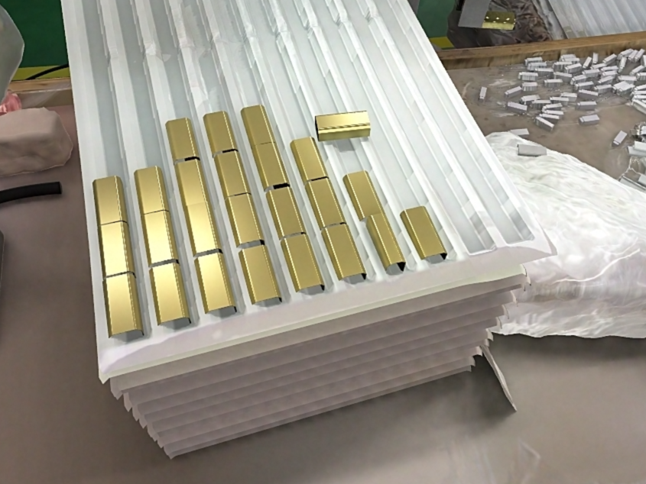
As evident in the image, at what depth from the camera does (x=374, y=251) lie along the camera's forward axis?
38.4cm

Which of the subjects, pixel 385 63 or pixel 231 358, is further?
pixel 385 63

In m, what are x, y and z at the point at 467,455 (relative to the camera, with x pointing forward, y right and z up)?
(0.556, 0.139, -0.205)

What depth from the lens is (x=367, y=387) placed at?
54.0 centimetres

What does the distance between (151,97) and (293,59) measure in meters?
0.119

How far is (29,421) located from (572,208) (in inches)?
22.04

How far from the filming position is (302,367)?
1.412 ft

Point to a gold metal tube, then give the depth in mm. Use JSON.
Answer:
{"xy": [491, 20], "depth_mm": 568}

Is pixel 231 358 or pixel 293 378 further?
pixel 293 378

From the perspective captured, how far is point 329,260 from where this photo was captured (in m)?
0.380

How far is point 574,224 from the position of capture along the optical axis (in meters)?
0.547

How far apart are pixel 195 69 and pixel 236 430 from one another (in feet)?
1.019

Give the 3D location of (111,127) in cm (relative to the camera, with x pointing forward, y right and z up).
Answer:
(45.1, -16.2, 8.8)

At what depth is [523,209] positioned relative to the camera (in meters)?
0.407

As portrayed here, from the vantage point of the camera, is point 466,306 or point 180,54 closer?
point 466,306

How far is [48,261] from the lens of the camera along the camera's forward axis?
65.6cm

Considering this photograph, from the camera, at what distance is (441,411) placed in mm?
578

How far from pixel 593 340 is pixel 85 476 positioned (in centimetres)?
52.8
